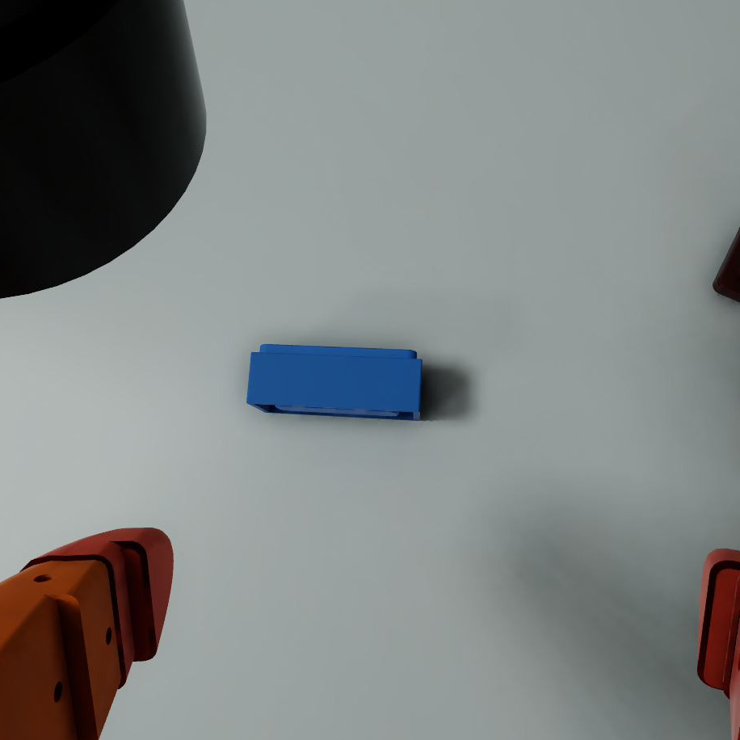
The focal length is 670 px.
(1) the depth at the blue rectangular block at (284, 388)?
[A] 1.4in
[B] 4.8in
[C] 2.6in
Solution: B
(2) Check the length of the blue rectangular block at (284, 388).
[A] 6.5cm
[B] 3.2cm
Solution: B
